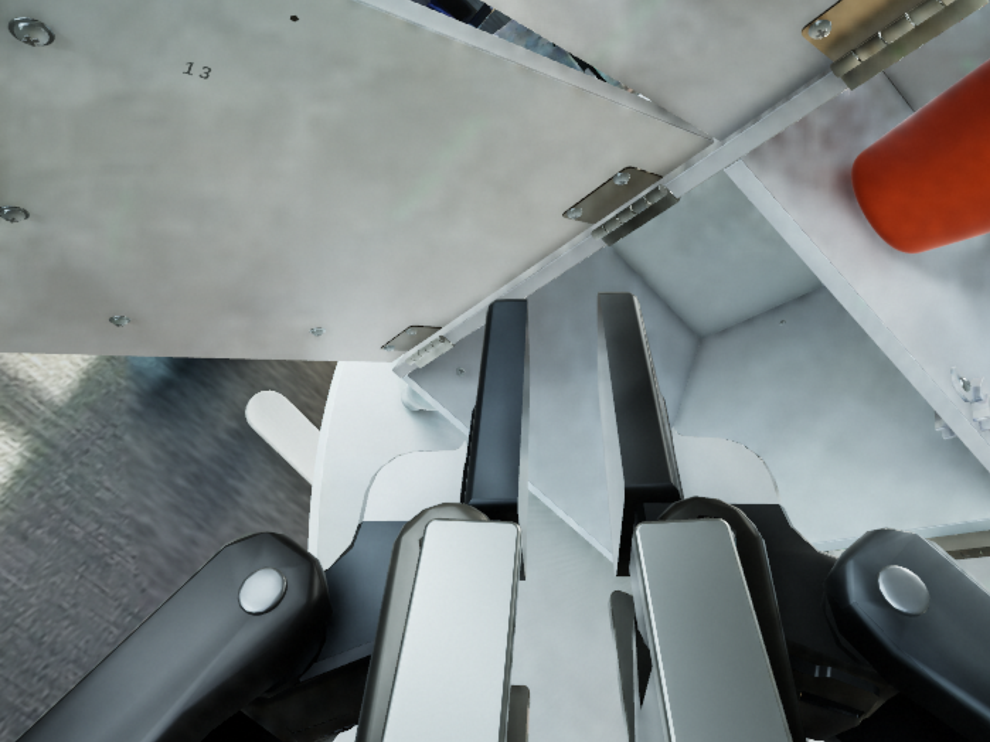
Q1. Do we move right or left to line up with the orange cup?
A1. Right.

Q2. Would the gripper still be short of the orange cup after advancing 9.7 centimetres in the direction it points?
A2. Yes.

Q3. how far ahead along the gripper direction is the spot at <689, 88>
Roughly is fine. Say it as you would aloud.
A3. Fifteen centimetres.

